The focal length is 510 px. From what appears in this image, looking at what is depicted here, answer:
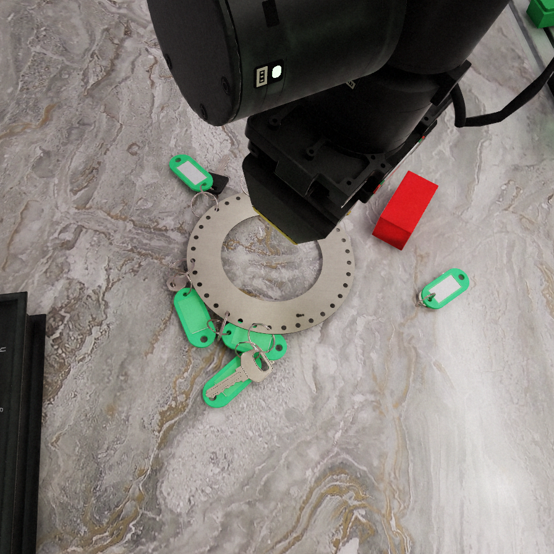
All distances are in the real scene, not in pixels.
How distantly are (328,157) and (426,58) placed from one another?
0.228 ft

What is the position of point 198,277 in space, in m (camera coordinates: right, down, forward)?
(-0.062, 0.001, 0.406)

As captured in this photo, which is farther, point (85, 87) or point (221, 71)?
point (85, 87)

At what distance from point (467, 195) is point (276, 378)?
10.00 inches

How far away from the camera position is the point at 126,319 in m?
0.40

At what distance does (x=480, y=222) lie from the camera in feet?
1.52

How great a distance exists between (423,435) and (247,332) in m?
0.15

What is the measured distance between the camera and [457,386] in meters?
0.39

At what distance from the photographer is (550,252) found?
1.494ft

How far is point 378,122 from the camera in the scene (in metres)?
0.22

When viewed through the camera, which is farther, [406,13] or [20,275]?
[20,275]

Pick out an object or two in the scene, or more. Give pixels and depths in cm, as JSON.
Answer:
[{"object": "red block", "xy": [413, 190], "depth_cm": 43.7}, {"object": "green block", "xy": [551, 7], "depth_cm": 58.3}, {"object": "green key tag", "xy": [443, 291], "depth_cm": 42.3}]

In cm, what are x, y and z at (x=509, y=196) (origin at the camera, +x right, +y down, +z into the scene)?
(22.2, -7.6, 48.1)

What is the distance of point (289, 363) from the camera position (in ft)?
1.28

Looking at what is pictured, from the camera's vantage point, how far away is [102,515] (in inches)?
13.24

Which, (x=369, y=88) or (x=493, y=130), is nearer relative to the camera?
(x=369, y=88)

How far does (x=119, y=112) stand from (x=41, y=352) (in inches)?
9.52

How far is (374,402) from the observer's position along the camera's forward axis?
1.255ft
